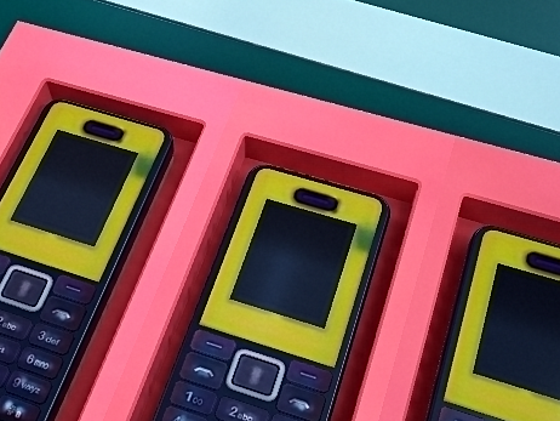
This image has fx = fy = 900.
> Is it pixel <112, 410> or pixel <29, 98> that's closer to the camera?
Pixel <112, 410>.
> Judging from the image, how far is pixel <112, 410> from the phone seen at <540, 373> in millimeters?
125 millimeters.
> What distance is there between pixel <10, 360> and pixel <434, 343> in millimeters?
132 millimeters.
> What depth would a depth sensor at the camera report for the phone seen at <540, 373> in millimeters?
269 millimeters.
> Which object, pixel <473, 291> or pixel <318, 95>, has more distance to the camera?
Pixel <318, 95>.
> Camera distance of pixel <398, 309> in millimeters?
277 millimeters.
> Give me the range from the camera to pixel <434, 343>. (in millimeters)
288 millimeters.
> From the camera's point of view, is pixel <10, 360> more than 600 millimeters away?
No.
